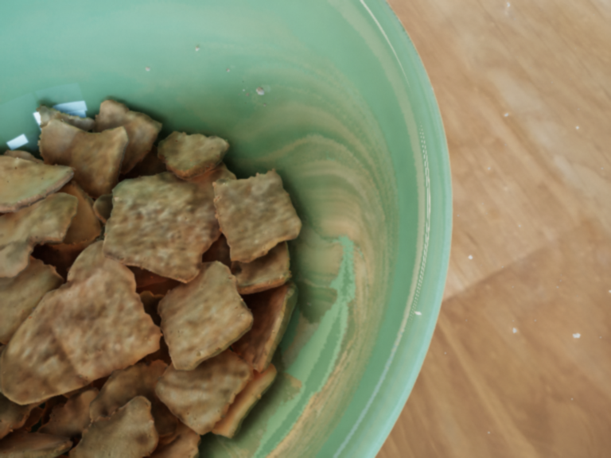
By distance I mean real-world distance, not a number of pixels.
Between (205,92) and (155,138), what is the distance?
0.061ft

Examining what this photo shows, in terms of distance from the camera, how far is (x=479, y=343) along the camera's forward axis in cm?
18.4

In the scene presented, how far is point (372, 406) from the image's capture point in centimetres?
10.5

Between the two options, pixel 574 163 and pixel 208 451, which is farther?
pixel 574 163

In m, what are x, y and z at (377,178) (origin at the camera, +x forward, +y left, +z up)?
(0.132, -0.013, 0.009)

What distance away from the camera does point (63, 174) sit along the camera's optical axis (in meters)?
0.181

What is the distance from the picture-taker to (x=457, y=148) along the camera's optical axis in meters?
0.207

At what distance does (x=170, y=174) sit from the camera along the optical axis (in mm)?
183

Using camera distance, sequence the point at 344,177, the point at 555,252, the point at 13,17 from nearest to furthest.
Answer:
1. the point at 344,177
2. the point at 13,17
3. the point at 555,252

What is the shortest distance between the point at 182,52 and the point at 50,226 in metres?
0.054

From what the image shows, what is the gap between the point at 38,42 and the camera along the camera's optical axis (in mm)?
177

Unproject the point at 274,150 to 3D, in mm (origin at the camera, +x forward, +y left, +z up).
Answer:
(178, 8, 20)

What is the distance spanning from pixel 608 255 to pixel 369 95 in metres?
0.096

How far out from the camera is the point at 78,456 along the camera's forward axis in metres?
0.155

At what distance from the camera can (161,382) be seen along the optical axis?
160 millimetres

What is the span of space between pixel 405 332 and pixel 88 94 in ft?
0.395

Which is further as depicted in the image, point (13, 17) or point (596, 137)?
point (596, 137)

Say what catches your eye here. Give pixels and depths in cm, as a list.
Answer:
- brown snack (50, 355): 15.7 cm
